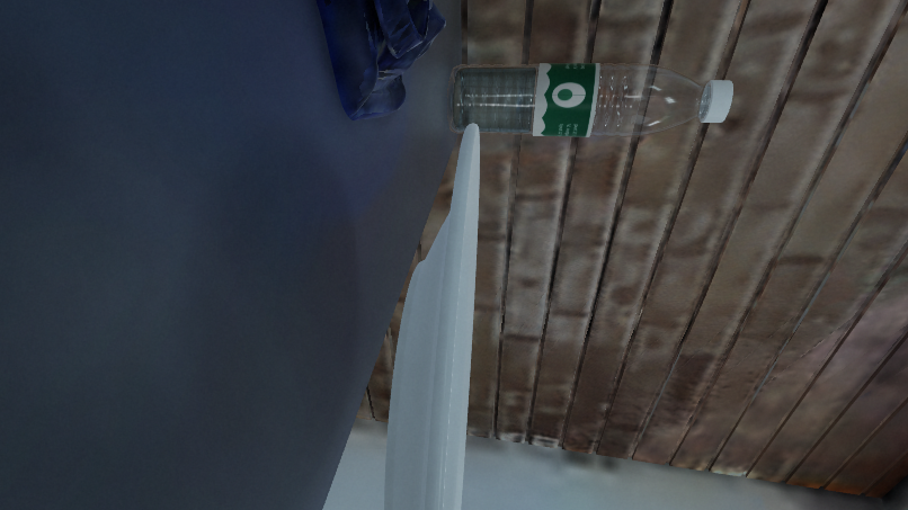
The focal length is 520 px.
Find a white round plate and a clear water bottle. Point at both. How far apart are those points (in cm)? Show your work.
White round plate: at (439, 443), depth ~ 7.1 cm
Clear water bottle: at (571, 99), depth ~ 44.6 cm
Difference in the image plane ~ 24.8 cm
Depth difference = 44.6 - 7.1 = 37.5 cm
Straight-line distance = sqrt(difference in the image plane**2 + depth difference**2) = sqrt(24.8**2 + 37.5**2) = 45.0 cm
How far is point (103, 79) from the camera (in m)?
0.109
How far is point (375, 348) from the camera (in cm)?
33.3
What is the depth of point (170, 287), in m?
0.136
